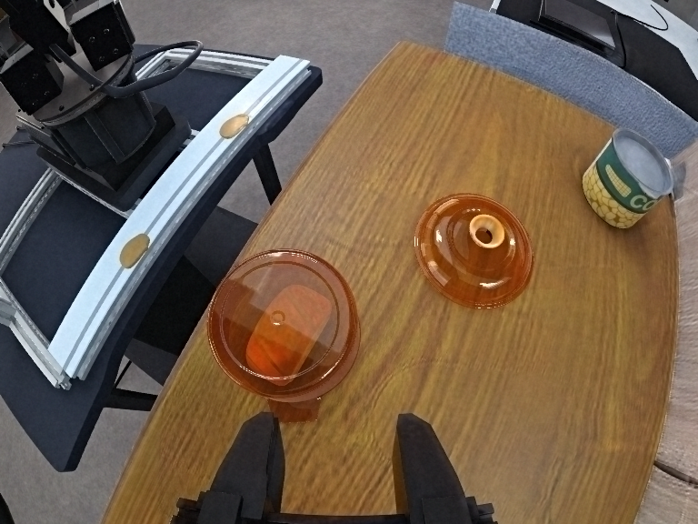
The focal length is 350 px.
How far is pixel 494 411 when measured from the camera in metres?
0.185

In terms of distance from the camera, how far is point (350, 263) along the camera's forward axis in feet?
0.747

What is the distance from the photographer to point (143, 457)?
17.5 cm

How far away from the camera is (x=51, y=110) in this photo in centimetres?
17.5

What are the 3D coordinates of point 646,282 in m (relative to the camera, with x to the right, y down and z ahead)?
(0.245, 0.017, 0.215)

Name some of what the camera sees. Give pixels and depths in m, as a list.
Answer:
- corn can (613, 201): 0.218 m
- reddish-brown pot (296, 296): 0.178 m
- dark grey square box (583, 23): 0.340 m
- orange transparent lid (446, 237): 0.215 m

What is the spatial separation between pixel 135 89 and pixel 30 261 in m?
0.258

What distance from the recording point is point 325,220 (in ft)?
0.791

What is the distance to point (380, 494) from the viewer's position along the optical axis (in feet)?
0.553

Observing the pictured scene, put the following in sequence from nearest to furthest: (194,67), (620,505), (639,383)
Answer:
(620,505) < (639,383) < (194,67)

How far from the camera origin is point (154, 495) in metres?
0.164

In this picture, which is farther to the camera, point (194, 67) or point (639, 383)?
point (194, 67)

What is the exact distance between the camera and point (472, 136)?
27.4 centimetres

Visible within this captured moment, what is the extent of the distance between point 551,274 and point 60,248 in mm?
459

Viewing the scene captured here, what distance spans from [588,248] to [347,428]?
8.63 inches

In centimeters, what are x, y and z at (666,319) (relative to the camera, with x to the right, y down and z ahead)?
(26.1, 4.7, 20.0)

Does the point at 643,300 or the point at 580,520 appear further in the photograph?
the point at 643,300

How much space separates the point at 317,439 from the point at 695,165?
0.416 m
